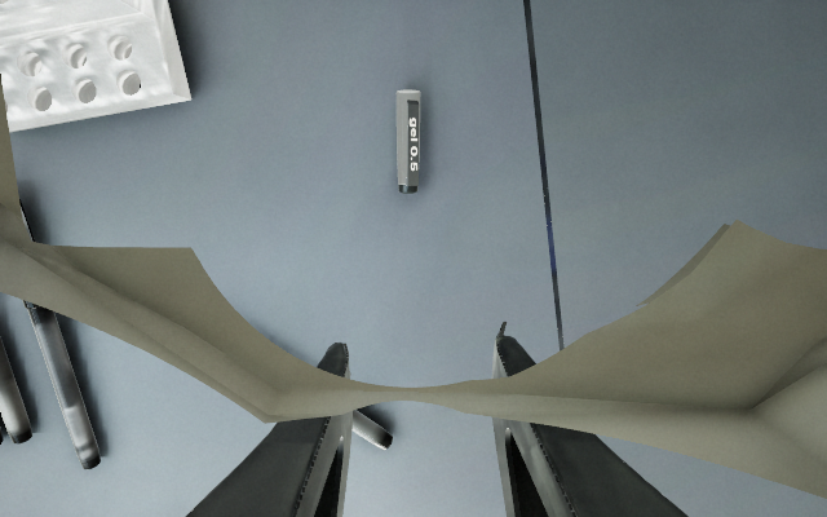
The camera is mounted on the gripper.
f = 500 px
From fingertips to the grey pen near (362, 422), what's the distance? A rough figure will do. Reply in plain English. Around 16cm, I'd say.
Is the pointing axis of your fingers within 4cm of the spot at (296, 216)? Write 1 for yes and 0 for no. 0
tool tip to the spot at (760, 63), distance please
A rough figure will do. Reply in plain English. 24cm, roughly.
Is the spot at (481, 493) leftward or rightward of the gripper? Reply in plain English. Right.
